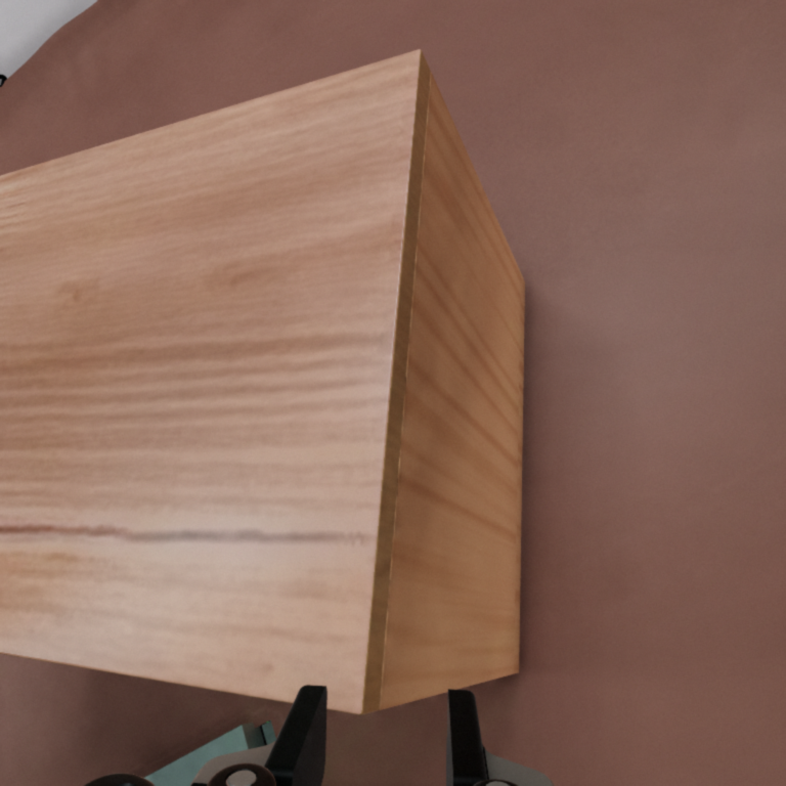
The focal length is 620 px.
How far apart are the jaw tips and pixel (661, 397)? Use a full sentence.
The Euclidean distance from the gripper fingertips to pixel (661, 397) is 11.6 inches.
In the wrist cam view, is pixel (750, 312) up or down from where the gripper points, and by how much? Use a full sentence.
The up/down move of the end effector in its own frame that lines it up with pixel (750, 312) is 5.3 inches up.
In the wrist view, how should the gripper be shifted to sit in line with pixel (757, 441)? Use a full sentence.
To center pixel (757, 441) on the tool axis, the gripper moves 7.7 inches right and 2.3 inches up.
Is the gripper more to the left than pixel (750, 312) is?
yes
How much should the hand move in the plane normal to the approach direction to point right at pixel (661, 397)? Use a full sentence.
Aligning the claw with pixel (661, 397) in the gripper's own frame takes 6.0 inches right and 3.2 inches up.
